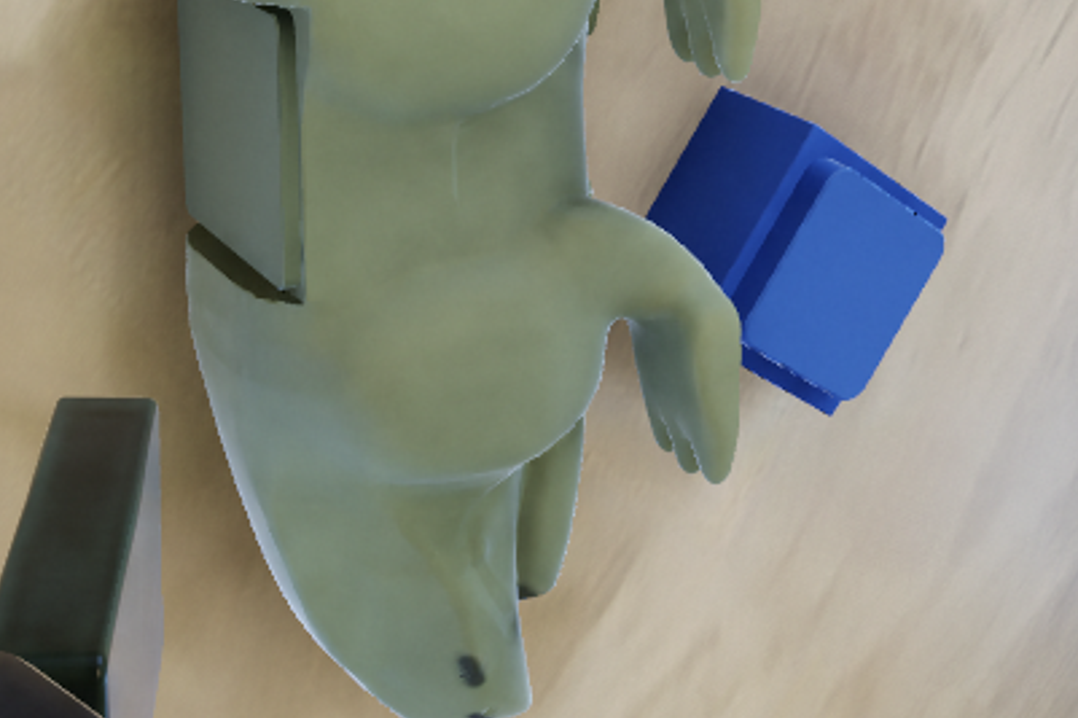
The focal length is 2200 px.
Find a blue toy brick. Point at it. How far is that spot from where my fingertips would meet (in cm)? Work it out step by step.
Where the fingertips would meet: pixel (718, 447), depth ≈ 17.2 cm
Blue toy brick: pixel (751, 173), depth ≈ 28.8 cm
Forward = object depth − fingertip depth = 28.8 − 17.2 = 11.6 cm
Right of the fingertips ≈ 2.0 cm
Down from the fingertips ≈ -3.1 cm
Distance = √(forward² + right² + down²) = √(11.6² + 2.0² + (-3.1)²) = 12.2 cm
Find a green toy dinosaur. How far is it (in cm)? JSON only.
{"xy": [415, 436], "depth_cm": 23.8}
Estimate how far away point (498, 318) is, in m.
0.237
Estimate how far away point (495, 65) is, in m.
0.227
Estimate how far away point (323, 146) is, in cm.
22.6
